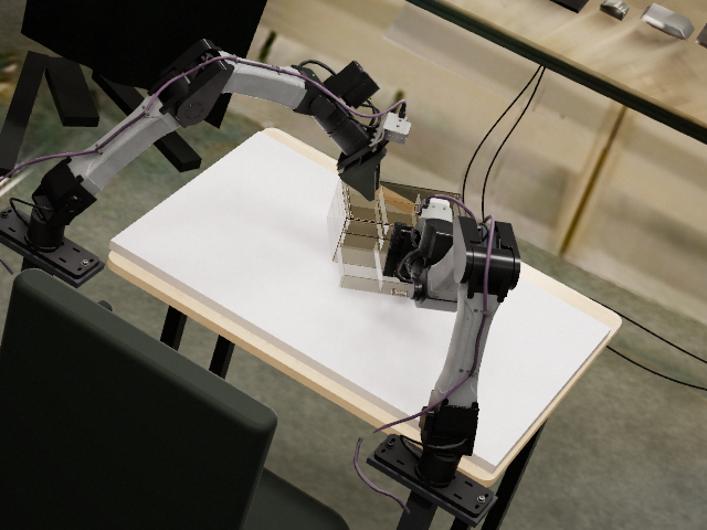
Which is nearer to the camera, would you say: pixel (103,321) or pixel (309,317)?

pixel (103,321)

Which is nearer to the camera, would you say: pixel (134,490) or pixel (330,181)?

pixel (134,490)

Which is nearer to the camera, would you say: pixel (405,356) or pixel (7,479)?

pixel (7,479)

